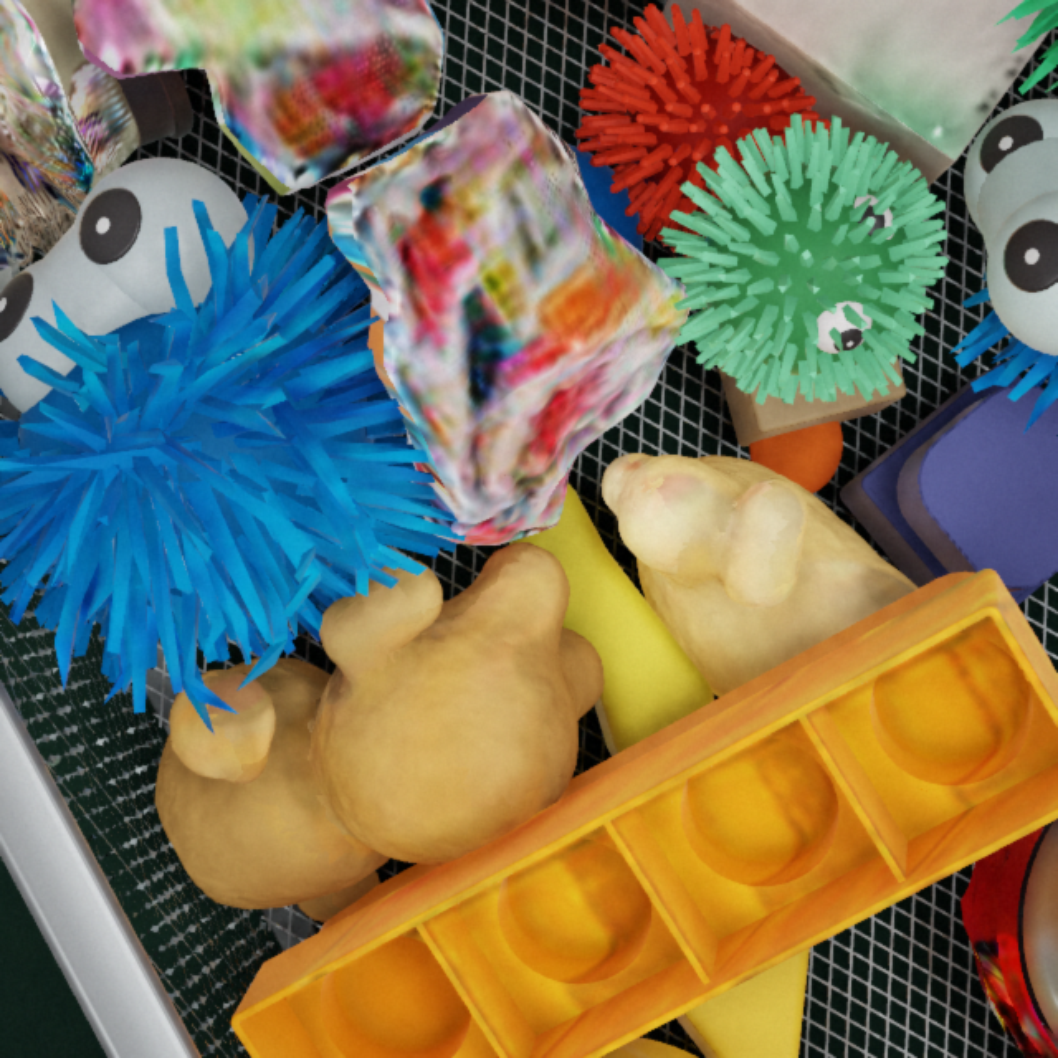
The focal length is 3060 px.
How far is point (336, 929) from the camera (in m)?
0.451
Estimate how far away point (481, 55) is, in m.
0.500
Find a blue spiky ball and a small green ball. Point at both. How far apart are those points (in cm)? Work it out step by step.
Blue spiky ball: pixel (174, 414), depth ≈ 41.9 cm
Small green ball: pixel (779, 303), depth ≈ 43.9 cm
Gap in the image plane ≈ 8.6 cm
Depth gap = 43.9 − 41.9 = 2.0 cm
Total distance = √(gap in the image plane² + depth gap²) = √(8.6² + 2.0²) = 8.8 cm
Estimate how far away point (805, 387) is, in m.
0.444
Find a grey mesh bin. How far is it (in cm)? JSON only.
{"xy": [101, 956], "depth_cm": 41.1}
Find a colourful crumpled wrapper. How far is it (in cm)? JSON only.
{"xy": [462, 237], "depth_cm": 42.2}
